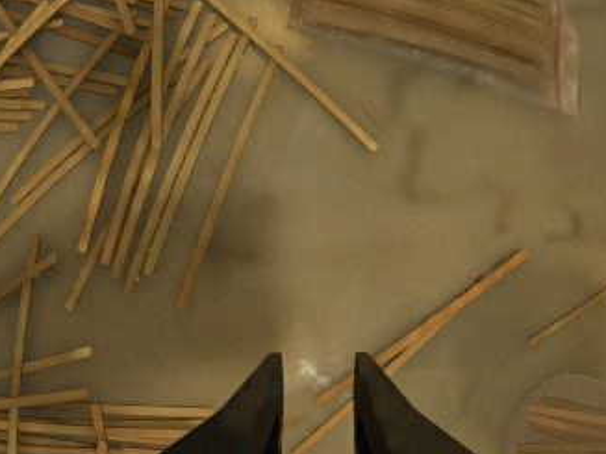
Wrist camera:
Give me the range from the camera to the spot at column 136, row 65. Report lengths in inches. Approx. 8.0 inches.
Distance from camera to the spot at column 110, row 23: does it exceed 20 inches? No.
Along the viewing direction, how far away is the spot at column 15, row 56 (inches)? Approx. 8.0 inches.
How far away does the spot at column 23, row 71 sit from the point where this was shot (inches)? Approx. 8.0 inches.
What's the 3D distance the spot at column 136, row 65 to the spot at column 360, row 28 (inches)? Approx. 4.2 inches.
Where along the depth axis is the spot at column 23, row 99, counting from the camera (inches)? Approx. 8.0 inches.
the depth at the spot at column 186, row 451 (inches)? Approx. 2.5 inches.
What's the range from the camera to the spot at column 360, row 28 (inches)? Approx. 8.7 inches.
